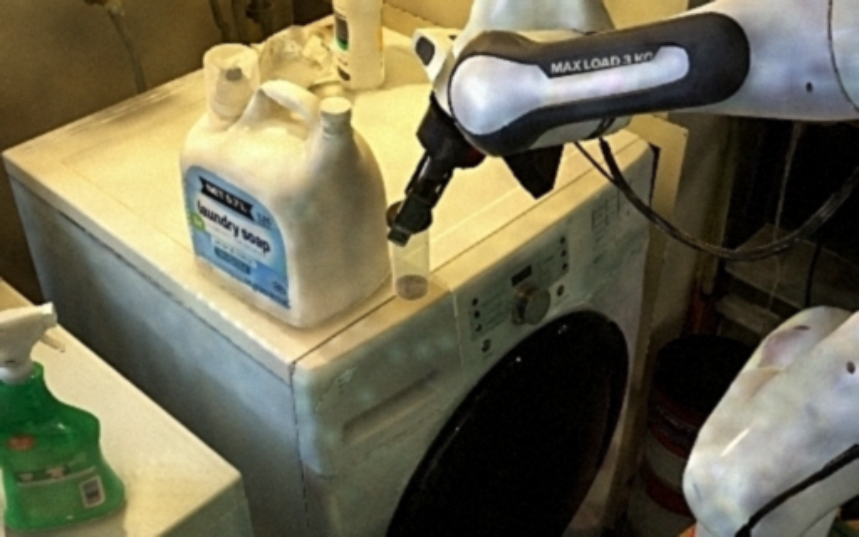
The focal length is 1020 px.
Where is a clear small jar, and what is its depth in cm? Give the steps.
Location: (418, 255)
Endpoints: (392, 264), (429, 264)
Size in the image = 429 - 392 = 37 px
Physical size ≈ 4.0 cm
Depth = focal length * physical size / size in the image = 1020 * 4.0 / 37 = 110.3 cm
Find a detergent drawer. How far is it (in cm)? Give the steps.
Location: (348, 410)
Endpoints: (297, 428), (457, 328)
Size in the image = sqrt((457 - 297)^2 + (428 - 328)^2) = 189 px
Physical size ≈ 23.1 cm
Depth = focal length * physical size / size in the image = 1020 * 23.1 / 189 = 124.7 cm
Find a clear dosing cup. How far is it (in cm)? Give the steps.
Location: (237, 69)
Endpoints: (229, 44), (235, 115)
Size in the image = sqrt((235 - 229)^2 + (115 - 44)^2) = 71 px
Physical size ≈ 8.0 cm
Depth = focal length * physical size / size in the image = 1020 * 8.0 / 71 = 114.9 cm
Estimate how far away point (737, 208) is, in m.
2.08
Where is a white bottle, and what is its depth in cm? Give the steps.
Location: (354, 36)
Endpoints: (334, 45), (383, 44)
Size in the image = sqrt((383 - 334)^2 + (45 - 44)^2) = 49 px
Physical size ≈ 7.9 cm
Depth = focal length * physical size / size in the image = 1020 * 7.9 / 49 = 164.4 cm
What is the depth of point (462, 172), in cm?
144.0
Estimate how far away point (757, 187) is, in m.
1.96
